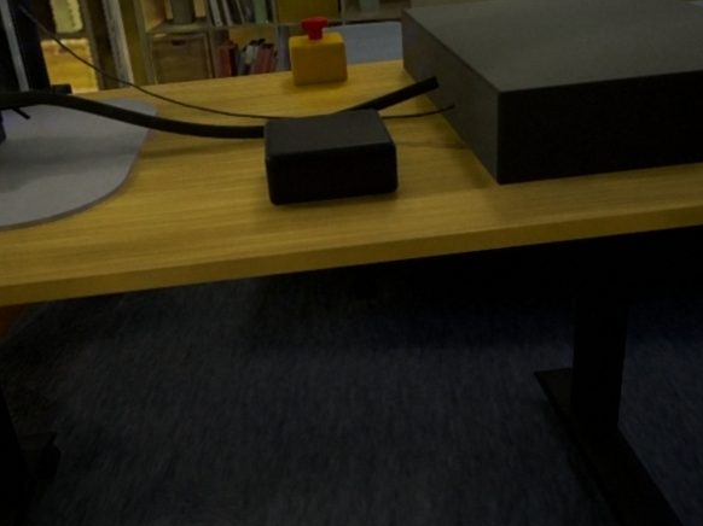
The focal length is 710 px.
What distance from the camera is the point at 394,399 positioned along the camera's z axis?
1.553 metres

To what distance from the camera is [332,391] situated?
1589 mm

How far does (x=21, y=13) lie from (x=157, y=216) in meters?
0.566

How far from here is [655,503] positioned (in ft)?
3.858

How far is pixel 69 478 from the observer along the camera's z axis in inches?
55.66

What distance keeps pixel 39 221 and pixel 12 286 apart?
0.113m

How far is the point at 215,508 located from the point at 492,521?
0.486 m

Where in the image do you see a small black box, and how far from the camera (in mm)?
(321, 147), 634 mm

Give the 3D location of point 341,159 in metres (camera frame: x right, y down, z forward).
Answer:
(-0.010, -0.093, 0.634)

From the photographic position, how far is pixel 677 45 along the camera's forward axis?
71.6 cm

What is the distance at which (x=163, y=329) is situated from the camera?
1.843 m

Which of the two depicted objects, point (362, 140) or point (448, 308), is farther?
point (448, 308)

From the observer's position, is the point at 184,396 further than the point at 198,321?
No

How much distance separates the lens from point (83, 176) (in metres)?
0.743

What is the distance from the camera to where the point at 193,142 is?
2.740ft

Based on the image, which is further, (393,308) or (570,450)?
(393,308)

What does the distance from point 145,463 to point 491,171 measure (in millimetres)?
1046

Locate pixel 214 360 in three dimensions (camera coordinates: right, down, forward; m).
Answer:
(-0.327, 0.227, 1.717)
